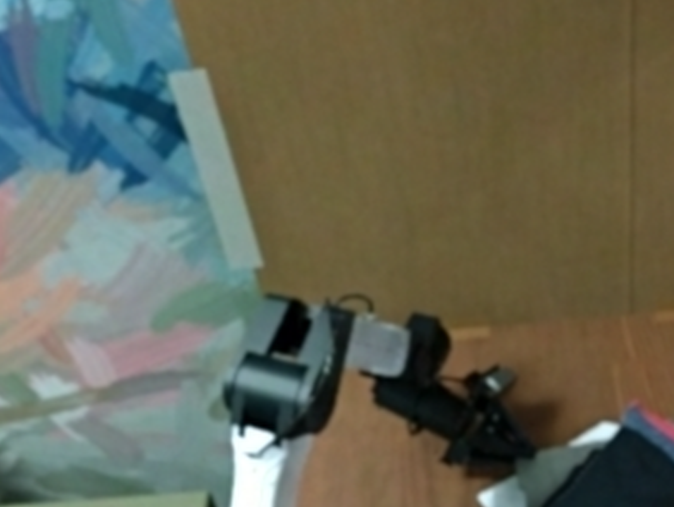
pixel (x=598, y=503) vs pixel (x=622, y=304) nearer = pixel (x=598, y=503)
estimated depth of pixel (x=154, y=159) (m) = 1.34
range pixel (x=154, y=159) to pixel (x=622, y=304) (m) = 0.67
